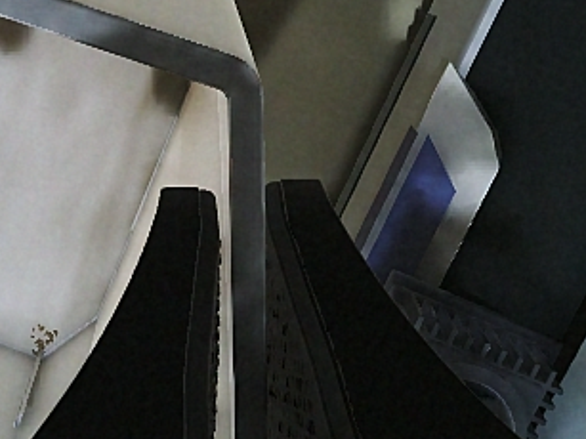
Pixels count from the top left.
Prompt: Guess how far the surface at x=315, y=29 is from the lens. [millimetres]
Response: 571 mm

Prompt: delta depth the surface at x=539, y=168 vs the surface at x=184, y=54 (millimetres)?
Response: 334 mm

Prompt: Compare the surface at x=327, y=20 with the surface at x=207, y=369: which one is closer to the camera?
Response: the surface at x=207, y=369

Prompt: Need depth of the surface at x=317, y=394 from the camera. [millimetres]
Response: 92 mm

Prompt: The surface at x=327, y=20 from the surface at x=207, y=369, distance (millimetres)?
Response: 492 mm

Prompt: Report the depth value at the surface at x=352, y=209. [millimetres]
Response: 514 mm

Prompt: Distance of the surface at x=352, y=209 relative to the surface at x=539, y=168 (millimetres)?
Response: 112 mm

